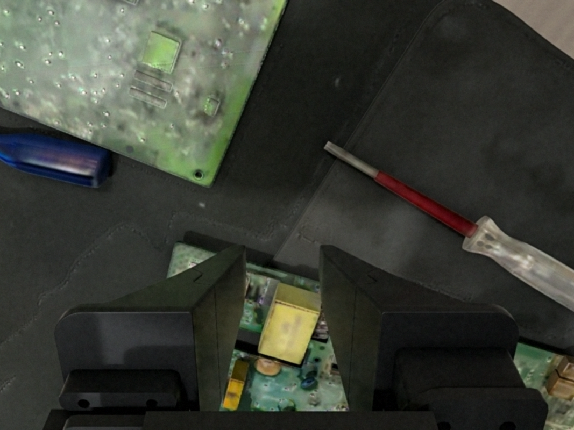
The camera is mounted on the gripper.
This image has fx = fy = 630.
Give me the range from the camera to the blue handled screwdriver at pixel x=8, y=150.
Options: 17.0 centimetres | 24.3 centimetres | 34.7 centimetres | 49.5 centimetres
24.3 centimetres
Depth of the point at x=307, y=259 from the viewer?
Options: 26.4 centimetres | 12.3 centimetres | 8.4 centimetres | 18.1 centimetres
26.4 centimetres
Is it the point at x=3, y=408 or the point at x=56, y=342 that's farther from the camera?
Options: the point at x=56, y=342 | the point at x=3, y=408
the point at x=3, y=408
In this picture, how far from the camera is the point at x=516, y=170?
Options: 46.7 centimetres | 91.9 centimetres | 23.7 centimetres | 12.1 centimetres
23.7 centimetres
